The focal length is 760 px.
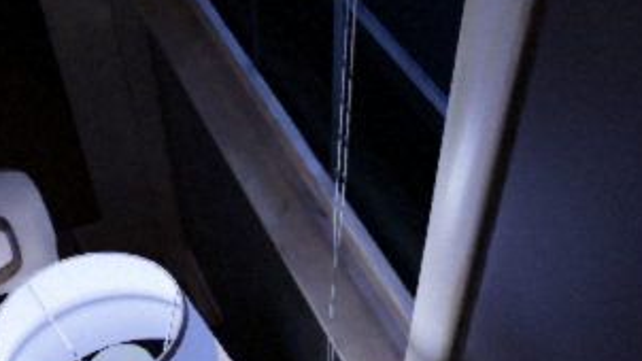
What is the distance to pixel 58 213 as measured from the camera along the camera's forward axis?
1805mm

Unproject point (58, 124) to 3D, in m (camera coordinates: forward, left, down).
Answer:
(1.663, 0.523, -0.108)

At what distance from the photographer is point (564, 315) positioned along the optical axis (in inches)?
18.95

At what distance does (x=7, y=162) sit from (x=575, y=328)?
144.4 centimetres

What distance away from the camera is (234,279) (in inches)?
60.89

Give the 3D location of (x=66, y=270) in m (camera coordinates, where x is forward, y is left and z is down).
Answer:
(0.669, 0.209, 0.077)

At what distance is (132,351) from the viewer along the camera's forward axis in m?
0.645

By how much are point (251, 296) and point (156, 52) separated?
52.1 centimetres

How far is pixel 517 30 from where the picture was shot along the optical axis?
435 mm

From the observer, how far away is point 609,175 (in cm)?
40.5

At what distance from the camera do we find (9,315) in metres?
0.643

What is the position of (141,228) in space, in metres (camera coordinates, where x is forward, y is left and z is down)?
(1.931, 0.428, 0.121)

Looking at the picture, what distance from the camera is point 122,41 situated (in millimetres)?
1561

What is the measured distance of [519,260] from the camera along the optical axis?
0.516m
